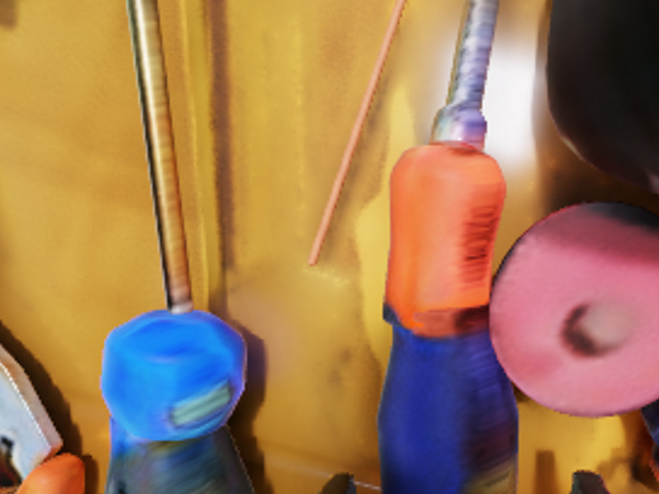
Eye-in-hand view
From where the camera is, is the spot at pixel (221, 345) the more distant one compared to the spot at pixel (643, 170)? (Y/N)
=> Y
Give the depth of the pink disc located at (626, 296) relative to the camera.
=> 8.0 cm
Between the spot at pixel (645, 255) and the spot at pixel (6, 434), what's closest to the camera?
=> the spot at pixel (645, 255)
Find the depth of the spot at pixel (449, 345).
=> 9.0 cm
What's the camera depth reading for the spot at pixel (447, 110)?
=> 10.1 cm
